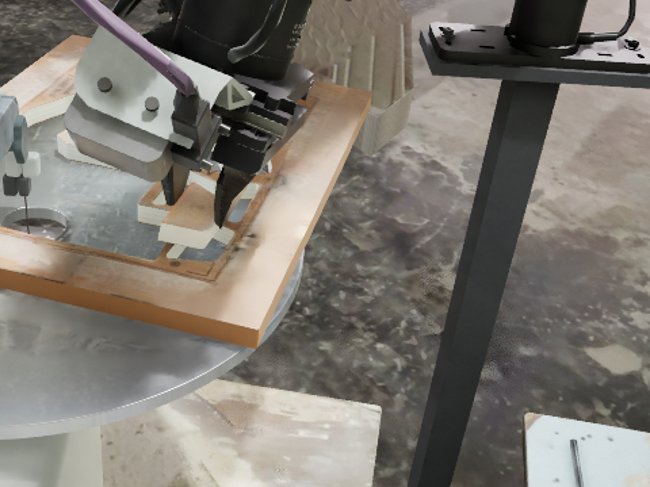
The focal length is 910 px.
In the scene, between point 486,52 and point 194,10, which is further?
point 486,52

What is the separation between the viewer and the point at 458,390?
1.070 metres

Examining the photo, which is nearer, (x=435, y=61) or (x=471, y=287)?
(x=435, y=61)

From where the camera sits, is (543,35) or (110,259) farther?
(543,35)

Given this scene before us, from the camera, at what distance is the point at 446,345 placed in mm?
1055

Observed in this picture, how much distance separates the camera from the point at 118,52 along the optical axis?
13.88 inches

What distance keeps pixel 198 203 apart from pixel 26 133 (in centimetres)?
10.8

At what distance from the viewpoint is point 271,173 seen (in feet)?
1.946

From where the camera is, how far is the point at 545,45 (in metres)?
0.818

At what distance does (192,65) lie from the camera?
13.91 inches

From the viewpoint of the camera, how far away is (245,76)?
1.351 ft

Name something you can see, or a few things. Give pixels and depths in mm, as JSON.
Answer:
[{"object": "wooden frame panel", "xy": [248, 276], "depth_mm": 496}]

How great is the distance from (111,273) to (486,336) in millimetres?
622

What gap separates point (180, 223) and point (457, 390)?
25.46 inches

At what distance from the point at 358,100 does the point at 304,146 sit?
0.094m

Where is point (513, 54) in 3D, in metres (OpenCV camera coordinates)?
(0.169, -0.169, 0.817)

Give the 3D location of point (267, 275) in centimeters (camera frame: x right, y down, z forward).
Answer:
(-3.2, 1.8, 49.9)

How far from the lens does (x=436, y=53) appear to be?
0.825m
